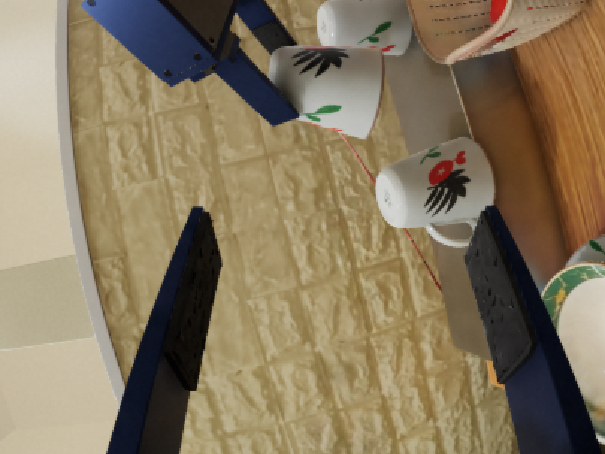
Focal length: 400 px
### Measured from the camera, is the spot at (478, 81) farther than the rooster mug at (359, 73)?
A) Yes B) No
A

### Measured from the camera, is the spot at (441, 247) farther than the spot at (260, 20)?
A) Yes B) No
A

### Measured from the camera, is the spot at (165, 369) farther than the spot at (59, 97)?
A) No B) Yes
A

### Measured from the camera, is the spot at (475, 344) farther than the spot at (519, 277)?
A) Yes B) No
A

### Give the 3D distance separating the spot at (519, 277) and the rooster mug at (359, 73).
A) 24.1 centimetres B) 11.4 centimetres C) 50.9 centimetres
A

